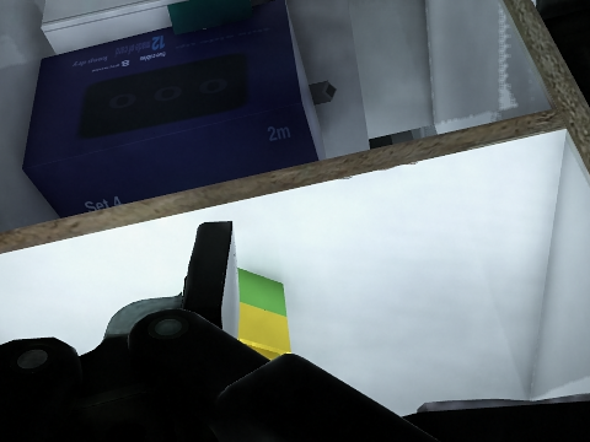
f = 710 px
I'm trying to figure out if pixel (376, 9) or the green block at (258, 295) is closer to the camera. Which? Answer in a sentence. The green block at (258, 295) is in front.
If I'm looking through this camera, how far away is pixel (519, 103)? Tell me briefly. Roughly 351mm.
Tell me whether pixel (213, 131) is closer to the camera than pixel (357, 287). No.
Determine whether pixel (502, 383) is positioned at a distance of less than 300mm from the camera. No.
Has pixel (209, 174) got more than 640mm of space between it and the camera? No.
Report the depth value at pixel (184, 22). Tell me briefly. Roughly 483mm from the viewpoint.
